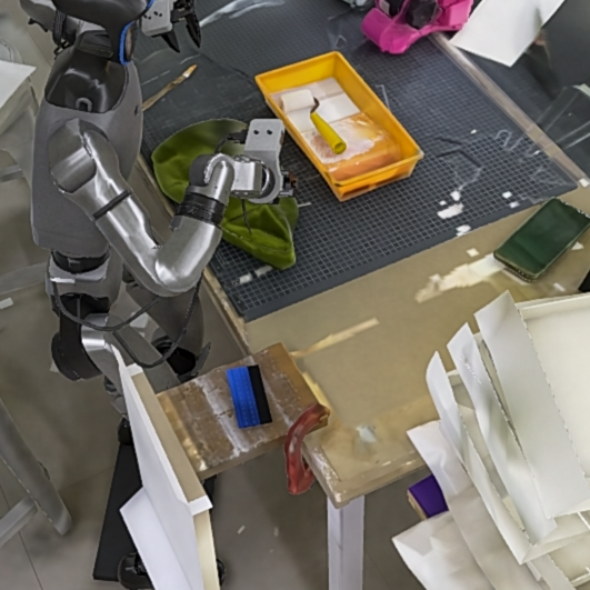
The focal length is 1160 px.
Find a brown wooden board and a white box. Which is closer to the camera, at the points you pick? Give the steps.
Brown wooden board: pixel (219, 441), depth ≈ 151.9 cm
White box: pixel (588, 416), depth ≈ 130.5 cm
Depths: 130.5 < 151.9
Closer: white box
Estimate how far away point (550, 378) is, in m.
1.34
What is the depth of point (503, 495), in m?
1.36
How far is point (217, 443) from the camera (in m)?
1.52
